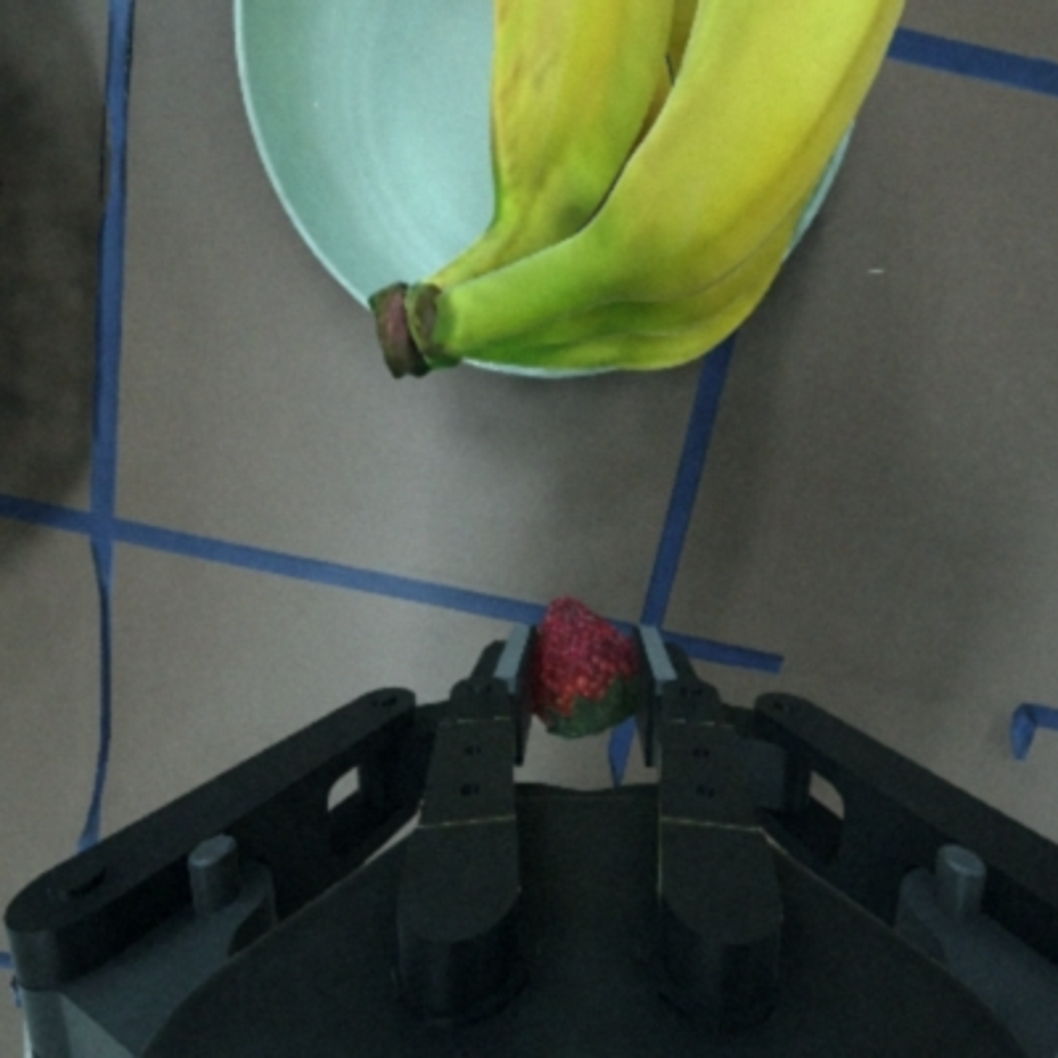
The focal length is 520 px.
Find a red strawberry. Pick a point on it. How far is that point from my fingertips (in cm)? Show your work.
Where the fingertips would meet: pixel (584, 668), depth ≈ 14.9 cm
Red strawberry: pixel (577, 649), depth ≈ 13.4 cm
Ahead = object depth − fingertip depth = 13.4 − 14.9 = -1.5 cm
Right of the fingertips ≈ -0.2 cm
Down from the fingertips ≈ -0.8 cm
Distance = √(ahead² + right² + down²) = √((-1.5)² + (-0.2)² + (-0.8)²) = 1.7 cm
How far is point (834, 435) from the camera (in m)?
0.21
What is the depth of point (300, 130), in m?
0.18
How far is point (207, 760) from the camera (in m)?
0.24
